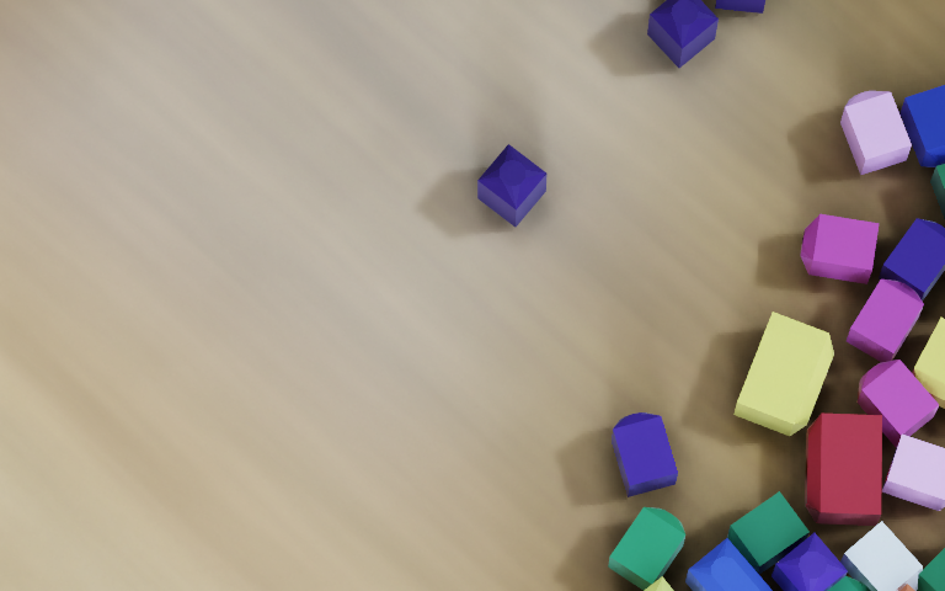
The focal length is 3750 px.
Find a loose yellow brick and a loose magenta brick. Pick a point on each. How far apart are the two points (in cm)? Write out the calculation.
Loose yellow brick: at (783, 371), depth: about 59.6 cm
Loose magenta brick: at (893, 310), depth: about 59.9 cm
Offset in the image plane: about 2.0 cm
Depth offset = 59.9 - 59.6 = 0.3 cm
Distance = sqrt(offset in the image plane^2 + depth offset^2) = sqrt(2.0^2 + 0.3^2) = 2.0 cm
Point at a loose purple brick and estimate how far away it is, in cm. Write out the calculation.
Location: (642, 473)
Edge pixels: (631, 413), (654, 489)
Size in pixels = sqrt((654 - 631)^2 + (489 - 413)^2) = 79 px
True size: about 1.3 cm
Depth = focal length * true size / size in pixels = 3750 * 1.3 / 79 = 61.7 cm
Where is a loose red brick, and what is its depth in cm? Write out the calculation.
Location: (828, 479)
Edge pixels: (842, 524), (845, 413)
Size in pixels = sqrt((845 - 842)^2 + (524 - 413)^2) = 111 px
True size: about 1.8 cm
Depth = focal length * true size / size in pixels = 3750 * 1.8 / 111 = 60.8 cm
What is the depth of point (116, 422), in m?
0.60
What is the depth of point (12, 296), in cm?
61.0
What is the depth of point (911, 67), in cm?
62.0
